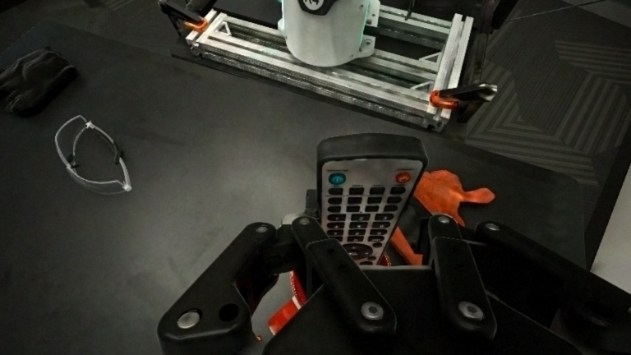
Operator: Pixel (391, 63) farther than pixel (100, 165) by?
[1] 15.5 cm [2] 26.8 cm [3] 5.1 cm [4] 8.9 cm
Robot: [4]
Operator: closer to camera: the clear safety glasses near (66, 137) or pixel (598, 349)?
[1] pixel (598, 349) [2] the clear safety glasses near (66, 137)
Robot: [1]
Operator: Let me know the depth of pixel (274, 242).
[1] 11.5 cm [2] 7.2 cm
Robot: [1]
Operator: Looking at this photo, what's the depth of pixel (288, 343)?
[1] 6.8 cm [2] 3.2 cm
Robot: [1]
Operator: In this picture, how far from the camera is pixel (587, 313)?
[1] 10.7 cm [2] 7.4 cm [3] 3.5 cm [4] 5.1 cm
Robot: [2]
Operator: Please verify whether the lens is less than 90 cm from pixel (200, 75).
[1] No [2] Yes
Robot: [2]
